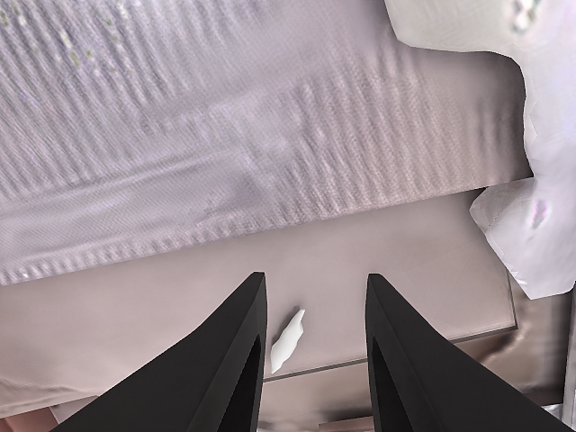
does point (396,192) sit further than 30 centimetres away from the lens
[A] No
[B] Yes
A
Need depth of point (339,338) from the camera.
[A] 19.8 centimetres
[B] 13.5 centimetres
A
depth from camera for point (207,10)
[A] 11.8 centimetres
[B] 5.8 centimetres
A
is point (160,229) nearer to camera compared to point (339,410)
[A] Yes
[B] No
A
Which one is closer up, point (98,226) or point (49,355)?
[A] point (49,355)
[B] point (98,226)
B
